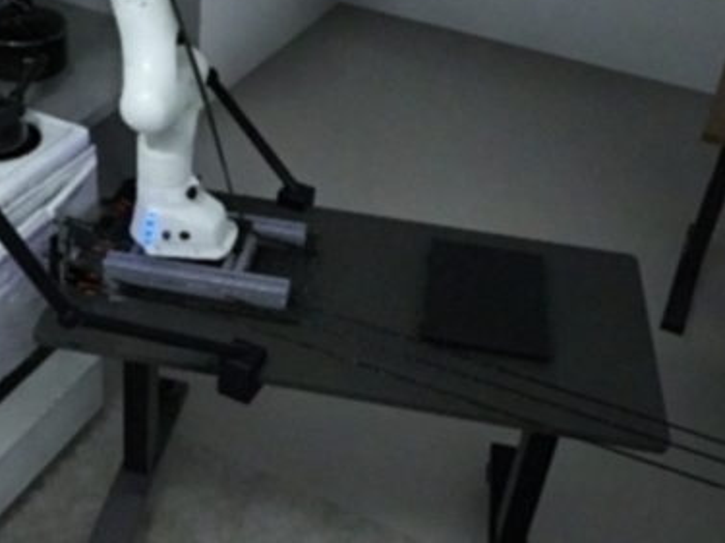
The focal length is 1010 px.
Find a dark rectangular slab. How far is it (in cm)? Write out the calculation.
Position in the image: (499, 308)
Endpoints: (423, 290), (546, 309)
Size in pixels = sqrt((546 - 423)**2 + (309 - 290)**2) = 124 px
Real size ~ 25.0 cm
Distance = focal length * real size / size in pixels = 1010 * 25.0 / 124 = 203.6 cm
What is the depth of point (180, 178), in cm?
201.1
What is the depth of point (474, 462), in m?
2.723
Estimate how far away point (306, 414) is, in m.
2.838
